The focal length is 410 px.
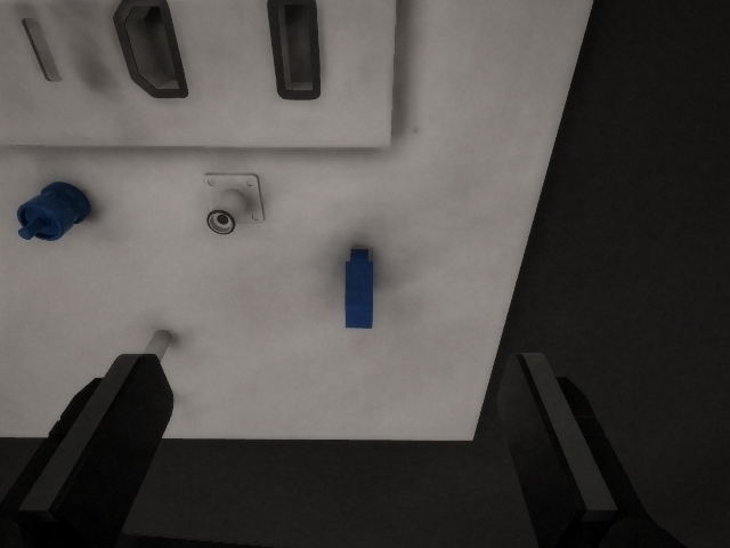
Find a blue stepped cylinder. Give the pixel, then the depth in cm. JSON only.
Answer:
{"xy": [55, 219], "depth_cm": 12.8}

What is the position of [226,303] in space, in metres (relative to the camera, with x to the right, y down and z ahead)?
(-0.055, 0.012, 0.165)

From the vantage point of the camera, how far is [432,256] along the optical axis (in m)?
0.15

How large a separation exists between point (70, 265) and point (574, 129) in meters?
0.18

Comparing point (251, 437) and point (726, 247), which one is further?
point (251, 437)

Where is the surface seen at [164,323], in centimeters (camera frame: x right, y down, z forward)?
(-8.3, 2.1, 17.2)

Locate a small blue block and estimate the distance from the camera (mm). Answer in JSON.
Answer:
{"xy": [362, 308], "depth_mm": 131}

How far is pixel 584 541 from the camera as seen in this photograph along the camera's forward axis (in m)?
0.07

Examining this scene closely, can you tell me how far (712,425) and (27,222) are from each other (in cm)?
32.2

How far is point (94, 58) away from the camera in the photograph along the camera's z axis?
106 mm

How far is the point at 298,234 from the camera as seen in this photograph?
146mm

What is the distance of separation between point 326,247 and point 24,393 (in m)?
0.17

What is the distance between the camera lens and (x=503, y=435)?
229 millimetres

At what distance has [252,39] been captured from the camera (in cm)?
10.3

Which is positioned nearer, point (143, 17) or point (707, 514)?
point (143, 17)

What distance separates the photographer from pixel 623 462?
24.5 centimetres

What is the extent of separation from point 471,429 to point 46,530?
18.5cm

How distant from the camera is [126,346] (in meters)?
0.18

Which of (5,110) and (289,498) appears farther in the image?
(289,498)
